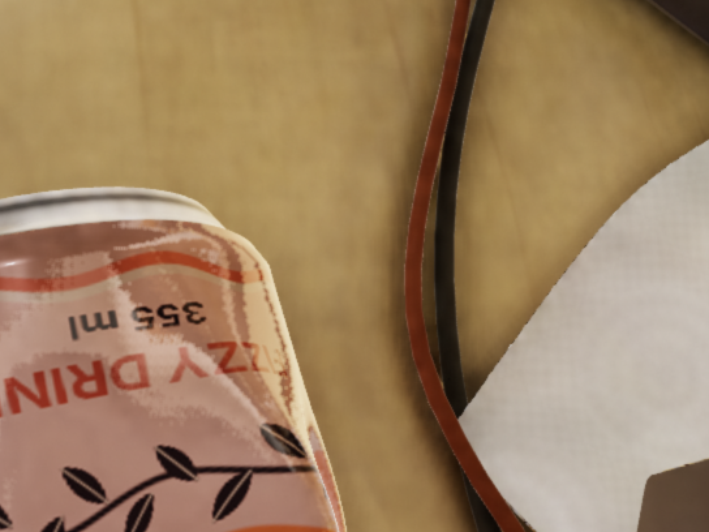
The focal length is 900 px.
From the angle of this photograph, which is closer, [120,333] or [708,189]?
[120,333]

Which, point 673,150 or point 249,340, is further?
point 673,150

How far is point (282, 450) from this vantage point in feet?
0.38

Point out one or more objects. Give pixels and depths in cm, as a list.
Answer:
- reddish-brown cable [433,381]: 17.7 cm

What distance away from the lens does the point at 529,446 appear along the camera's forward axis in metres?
0.18

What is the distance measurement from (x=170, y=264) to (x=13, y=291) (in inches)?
0.81

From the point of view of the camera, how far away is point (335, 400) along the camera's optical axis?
18.4 centimetres

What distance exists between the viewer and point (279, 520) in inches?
4.49

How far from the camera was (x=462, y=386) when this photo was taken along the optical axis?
18.4 cm

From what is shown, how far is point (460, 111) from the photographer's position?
0.20m

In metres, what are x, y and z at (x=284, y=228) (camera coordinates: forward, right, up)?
(0.197, -0.015, 0.008)

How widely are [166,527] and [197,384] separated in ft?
0.06

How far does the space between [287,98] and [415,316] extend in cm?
6.4

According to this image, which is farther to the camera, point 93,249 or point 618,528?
point 618,528

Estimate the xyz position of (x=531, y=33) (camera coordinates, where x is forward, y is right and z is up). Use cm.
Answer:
(23.1, 4.5, 5.9)

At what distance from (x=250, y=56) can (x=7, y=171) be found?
2.47 inches

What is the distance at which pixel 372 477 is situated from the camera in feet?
0.59

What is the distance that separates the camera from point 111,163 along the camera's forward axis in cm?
19.6
